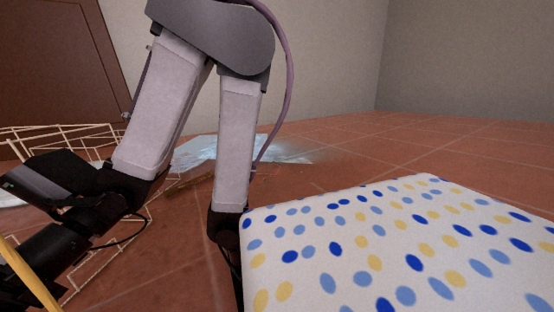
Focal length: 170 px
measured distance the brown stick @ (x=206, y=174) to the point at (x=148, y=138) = 54.1 cm
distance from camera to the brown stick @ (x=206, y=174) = 72.6 cm
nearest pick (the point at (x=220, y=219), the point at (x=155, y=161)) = the point at (x=155, y=161)
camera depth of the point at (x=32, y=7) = 102.9 cm
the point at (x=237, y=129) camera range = 22.9 cm
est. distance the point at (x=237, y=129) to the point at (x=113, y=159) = 15.7 cm
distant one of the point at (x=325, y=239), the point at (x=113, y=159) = the point at (x=113, y=159)
